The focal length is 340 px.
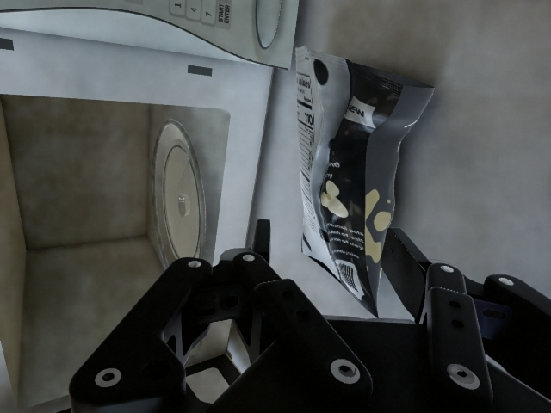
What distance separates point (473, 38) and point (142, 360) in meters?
0.223

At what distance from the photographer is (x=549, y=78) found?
163 mm

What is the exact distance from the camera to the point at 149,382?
0.230 ft

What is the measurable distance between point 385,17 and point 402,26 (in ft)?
0.059

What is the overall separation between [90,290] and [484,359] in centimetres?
60.3

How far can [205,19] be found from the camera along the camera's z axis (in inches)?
10.28

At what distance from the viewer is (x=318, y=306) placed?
1.092ft

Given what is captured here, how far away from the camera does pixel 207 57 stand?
30.7 cm

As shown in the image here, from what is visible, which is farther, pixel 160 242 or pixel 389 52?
pixel 160 242

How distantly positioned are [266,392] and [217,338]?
1.474 feet

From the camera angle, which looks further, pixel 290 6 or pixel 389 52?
pixel 290 6

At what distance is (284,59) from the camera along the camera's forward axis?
30.8cm

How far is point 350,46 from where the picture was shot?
0.879 ft

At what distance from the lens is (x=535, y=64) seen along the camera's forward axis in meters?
0.168

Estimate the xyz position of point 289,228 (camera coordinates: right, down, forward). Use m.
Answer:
(0.015, 0.024, 0.363)

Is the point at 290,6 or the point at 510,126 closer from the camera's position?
the point at 510,126

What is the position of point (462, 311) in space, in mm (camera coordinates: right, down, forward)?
(52, 29, 94)
